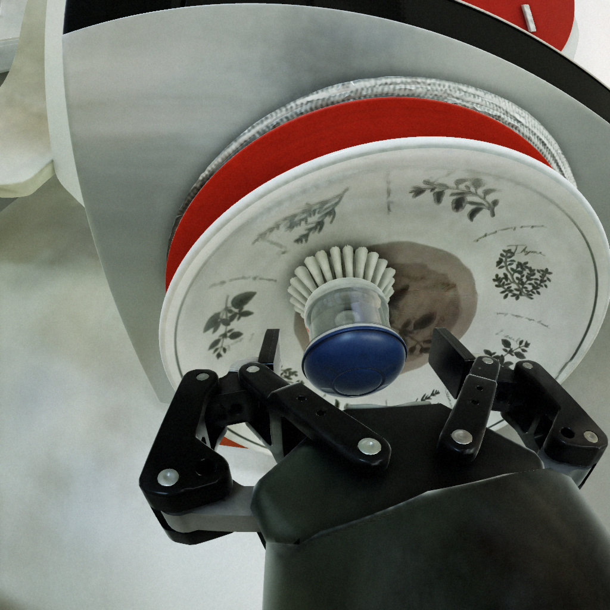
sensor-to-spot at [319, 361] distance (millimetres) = 154
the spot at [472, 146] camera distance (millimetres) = 94
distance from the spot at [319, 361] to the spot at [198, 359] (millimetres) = 105
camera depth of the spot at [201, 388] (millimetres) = 101
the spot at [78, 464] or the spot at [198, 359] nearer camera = spot at [198, 359]
